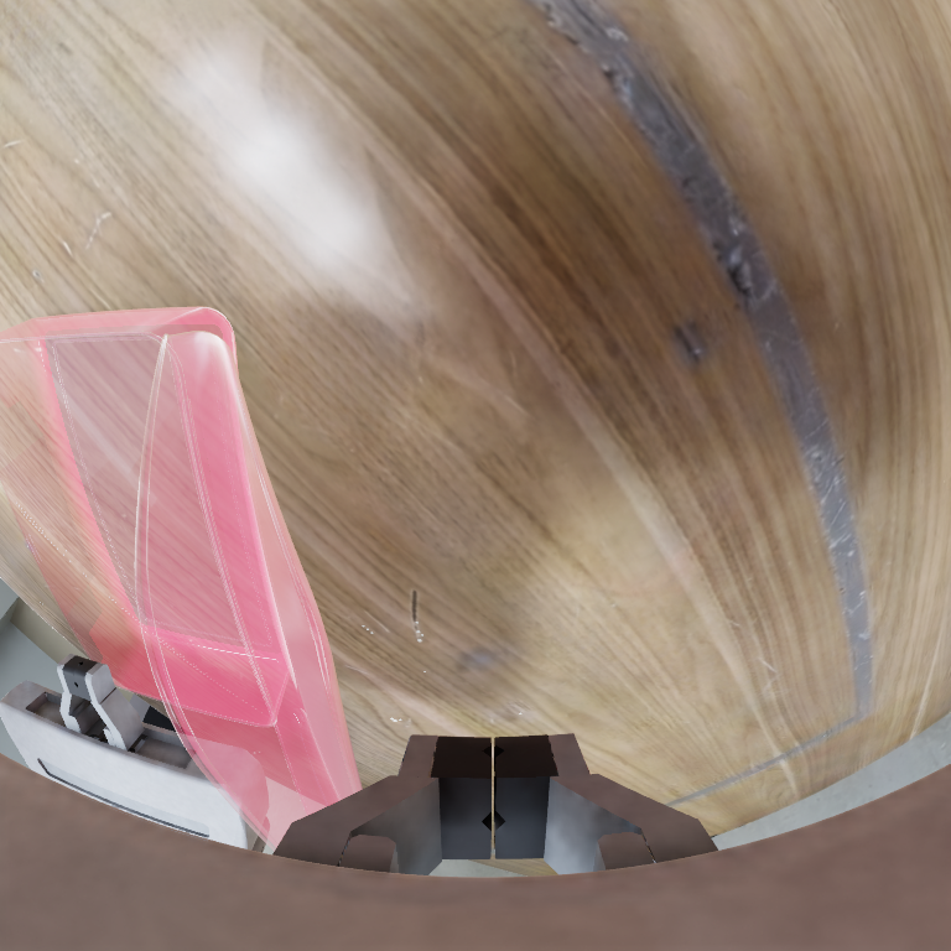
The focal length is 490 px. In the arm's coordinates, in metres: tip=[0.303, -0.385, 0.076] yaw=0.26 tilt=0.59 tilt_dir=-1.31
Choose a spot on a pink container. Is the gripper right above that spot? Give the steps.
Pink container: at (105, 478)
Going straight down, the gripper lands at: (488, 455)
Error right in the image ≈ -0.183 m
Error up in the image ≈ -0.009 m
Image right, in the arm's axes = (cos(yaw), sin(yaw)) = (cos(0.26), sin(0.26)) = (0.966, 0.257)
Image up, in the arm's axes = (-sin(yaw), cos(yaw)) = (-0.257, 0.966)
Move = error right × image right + error up × image up = -0.183 × (0.966, 0.257) + (-0.009) × (-0.257, 0.966) = (-0.174, -0.056) m
Target = tip + move = (0.303, -0.385) + (-0.174, -0.056) = (0.129, -0.441) m
Distance to move = √((-0.174)² + (-0.056)²) = 0.183 m
Lined up (within 0.02 m)? 0.183 ≥ 0.02, so no
